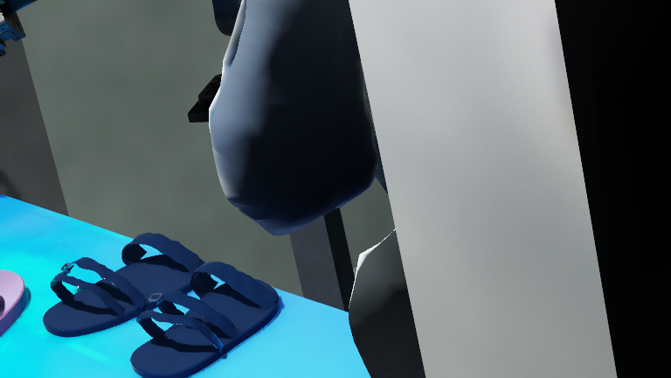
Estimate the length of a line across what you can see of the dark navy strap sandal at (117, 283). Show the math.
Physical size ≈ 16.7 cm
Edges: (45, 312), (195, 253)
Size in the image = √((195 − 45)² + (312 − 253)²) = 161 px
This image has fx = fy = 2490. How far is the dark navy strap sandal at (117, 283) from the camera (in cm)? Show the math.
Depth = focal length × physical size / size in the image = 2490 × 16.7 / 161 = 258.3 cm
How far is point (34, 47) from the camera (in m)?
3.77
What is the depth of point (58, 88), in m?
3.81
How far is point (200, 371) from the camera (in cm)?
244.1
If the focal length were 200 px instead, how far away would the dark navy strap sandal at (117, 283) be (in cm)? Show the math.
Depth = focal length × physical size / size in the image = 200 × 16.7 / 161 = 20.7 cm
